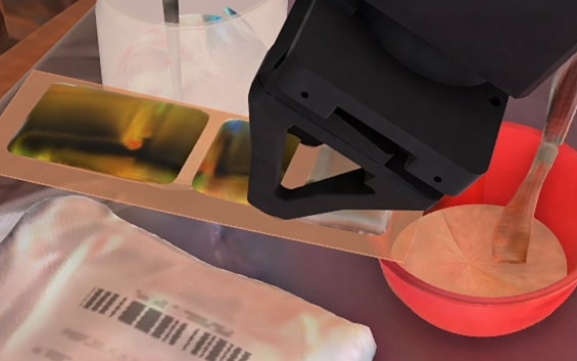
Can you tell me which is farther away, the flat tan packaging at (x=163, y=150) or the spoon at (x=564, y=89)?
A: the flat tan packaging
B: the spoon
B
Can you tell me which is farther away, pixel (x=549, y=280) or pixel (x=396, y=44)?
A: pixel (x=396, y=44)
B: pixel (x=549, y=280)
B
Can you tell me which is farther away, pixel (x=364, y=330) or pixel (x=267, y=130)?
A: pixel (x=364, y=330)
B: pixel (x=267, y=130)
A
